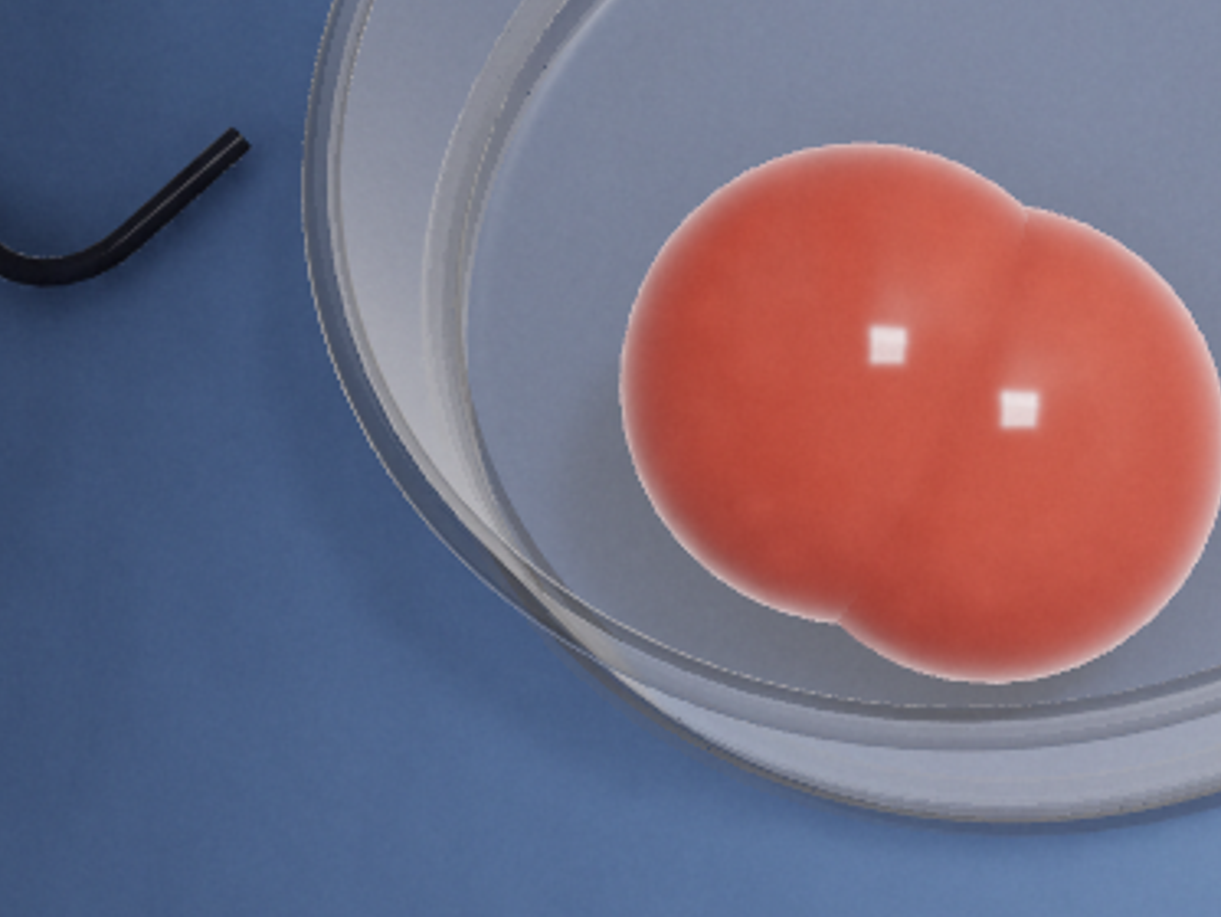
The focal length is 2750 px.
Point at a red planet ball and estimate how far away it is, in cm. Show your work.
Position in the image: (849, 424)
Edges: (644, 281), (1204, 547)
Size in the image = sqrt((1204 - 644)**2 + (547 - 281)**2) = 620 px
True size ~ 5.1 cm
Distance = focal length * true size / size in the image = 2750 * 5.1 / 620 = 22.6 cm
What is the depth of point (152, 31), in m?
0.299
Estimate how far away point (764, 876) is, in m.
0.244
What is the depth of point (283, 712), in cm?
25.9
